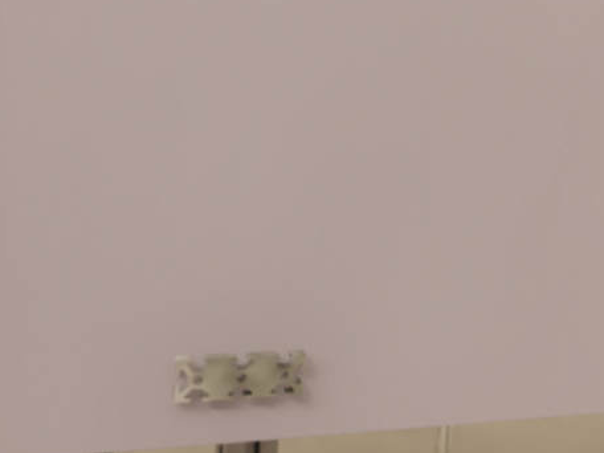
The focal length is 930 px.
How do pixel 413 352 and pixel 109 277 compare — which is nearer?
pixel 109 277

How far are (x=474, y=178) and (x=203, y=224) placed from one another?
0.199 meters

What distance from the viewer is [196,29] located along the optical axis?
0.588m

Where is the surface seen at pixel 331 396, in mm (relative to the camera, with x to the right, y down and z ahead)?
(21, 122, 670)

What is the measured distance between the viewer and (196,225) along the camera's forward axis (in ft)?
2.018

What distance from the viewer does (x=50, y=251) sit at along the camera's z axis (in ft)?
1.943

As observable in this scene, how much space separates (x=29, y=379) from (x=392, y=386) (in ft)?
0.834

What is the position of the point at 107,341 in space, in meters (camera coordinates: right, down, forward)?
(-0.127, 0.075, 0.615)

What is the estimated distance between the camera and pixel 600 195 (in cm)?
69.8

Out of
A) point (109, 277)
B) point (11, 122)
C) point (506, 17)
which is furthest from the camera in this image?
point (506, 17)

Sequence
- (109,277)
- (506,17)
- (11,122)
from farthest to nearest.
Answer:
(506,17) > (109,277) > (11,122)

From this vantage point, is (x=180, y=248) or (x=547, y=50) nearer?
(x=180, y=248)

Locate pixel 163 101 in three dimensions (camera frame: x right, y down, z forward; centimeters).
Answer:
(-8.8, -8.0, 59.2)

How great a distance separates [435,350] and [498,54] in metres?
0.219

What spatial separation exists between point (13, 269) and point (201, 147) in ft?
0.461

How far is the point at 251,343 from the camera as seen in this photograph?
64.4 cm

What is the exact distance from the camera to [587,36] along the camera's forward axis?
667 millimetres

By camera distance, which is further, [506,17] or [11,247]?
[506,17]

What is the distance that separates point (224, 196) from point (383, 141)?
117 mm

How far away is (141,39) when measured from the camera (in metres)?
0.580

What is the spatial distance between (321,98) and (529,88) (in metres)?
0.157

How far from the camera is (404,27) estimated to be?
0.626 metres

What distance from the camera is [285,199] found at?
62.8cm
